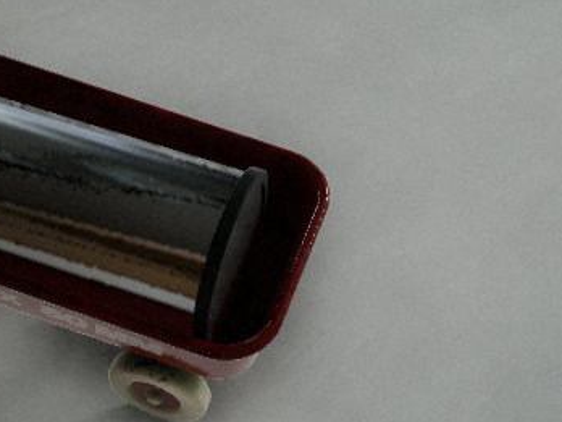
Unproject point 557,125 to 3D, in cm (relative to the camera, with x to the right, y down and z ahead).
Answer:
(8.1, -2.5, 24.3)

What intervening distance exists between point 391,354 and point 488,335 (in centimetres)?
2.5

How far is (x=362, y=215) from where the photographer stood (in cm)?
21.8

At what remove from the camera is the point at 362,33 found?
0.857 ft

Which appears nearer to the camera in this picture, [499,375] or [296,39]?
[499,375]

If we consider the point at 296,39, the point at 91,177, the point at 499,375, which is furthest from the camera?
the point at 296,39

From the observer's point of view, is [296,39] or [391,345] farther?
[296,39]

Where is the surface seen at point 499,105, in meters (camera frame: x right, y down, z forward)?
(0.065, -0.031, 0.246)

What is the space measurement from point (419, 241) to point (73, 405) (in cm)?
9.4

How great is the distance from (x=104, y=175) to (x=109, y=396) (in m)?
0.06

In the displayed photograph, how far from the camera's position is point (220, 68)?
0.25m

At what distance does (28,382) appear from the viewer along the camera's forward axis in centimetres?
18.5

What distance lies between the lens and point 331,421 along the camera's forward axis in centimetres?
18.3

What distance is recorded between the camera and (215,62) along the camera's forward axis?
0.25 m

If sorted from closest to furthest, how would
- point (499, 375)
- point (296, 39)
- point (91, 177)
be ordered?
point (91, 177) → point (499, 375) → point (296, 39)

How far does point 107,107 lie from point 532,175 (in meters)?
0.12

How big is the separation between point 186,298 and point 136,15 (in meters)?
0.14

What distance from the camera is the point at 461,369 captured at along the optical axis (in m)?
0.19

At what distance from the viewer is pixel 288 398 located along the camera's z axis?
18.6cm

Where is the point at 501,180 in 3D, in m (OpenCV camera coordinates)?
(0.061, -0.008, 0.229)

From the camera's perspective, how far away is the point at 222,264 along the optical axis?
0.467 ft

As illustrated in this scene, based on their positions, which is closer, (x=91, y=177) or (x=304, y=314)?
(x=91, y=177)

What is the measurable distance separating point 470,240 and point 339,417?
62 millimetres
